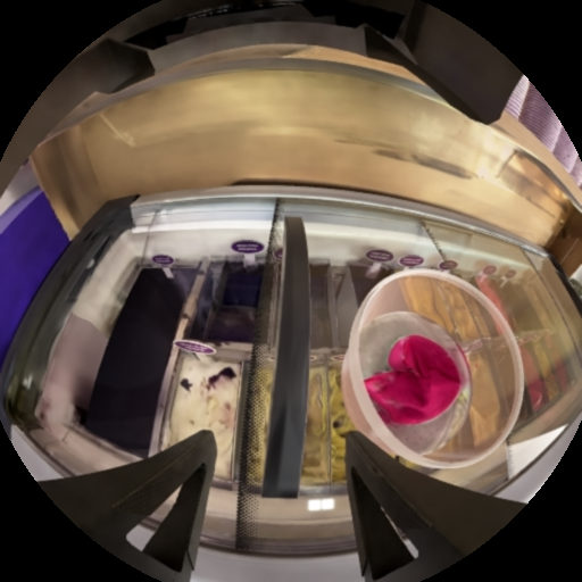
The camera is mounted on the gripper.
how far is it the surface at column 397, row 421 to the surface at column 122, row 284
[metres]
~0.600 m
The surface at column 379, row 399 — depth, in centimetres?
~16.8 cm
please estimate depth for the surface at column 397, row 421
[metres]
~0.155 m
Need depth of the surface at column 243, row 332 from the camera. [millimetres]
~403 mm
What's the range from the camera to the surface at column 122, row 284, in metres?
~0.434 m
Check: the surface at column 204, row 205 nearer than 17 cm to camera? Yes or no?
no
